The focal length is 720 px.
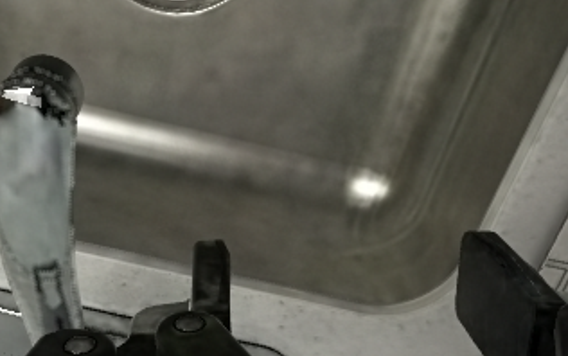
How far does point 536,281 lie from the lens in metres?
0.143

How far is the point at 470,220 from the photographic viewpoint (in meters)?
0.418

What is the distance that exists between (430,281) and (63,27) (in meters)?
0.285

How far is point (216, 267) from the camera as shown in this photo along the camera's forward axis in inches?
5.77

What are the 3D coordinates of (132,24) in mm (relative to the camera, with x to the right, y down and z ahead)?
(-103, -103, 474)

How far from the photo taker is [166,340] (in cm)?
11.5

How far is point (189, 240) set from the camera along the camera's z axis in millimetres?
435

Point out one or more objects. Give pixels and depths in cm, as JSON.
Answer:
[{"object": "faucet spout", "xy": [33, 236], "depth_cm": 20.6}]

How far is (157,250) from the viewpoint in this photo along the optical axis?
41.0cm

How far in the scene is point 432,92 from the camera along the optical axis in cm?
49.9

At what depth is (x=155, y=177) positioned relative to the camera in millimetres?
495

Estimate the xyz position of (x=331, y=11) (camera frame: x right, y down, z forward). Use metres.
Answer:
(0.028, -0.108, 0.485)

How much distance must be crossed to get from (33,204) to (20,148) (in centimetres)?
1.9
